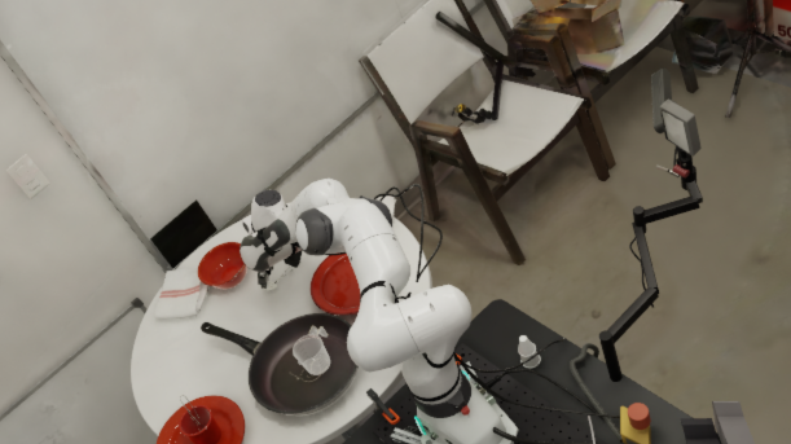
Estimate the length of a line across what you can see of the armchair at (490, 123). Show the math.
Real size ≈ 60.3 cm
Edges: (415, 157), (575, 86)
Size in the image = √((575 - 415)² + (157 - 86)²) = 175 px
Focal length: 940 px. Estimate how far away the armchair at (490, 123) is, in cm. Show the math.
Depth = focal length · real size / size in the image = 940 · 60.3 / 175 = 323.9 cm
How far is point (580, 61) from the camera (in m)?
3.350
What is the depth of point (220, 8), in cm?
291.4
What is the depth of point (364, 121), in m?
3.482
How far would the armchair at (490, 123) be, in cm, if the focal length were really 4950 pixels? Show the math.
Depth = focal length · real size / size in the image = 4950 · 60.3 / 175 = 1705.6 cm
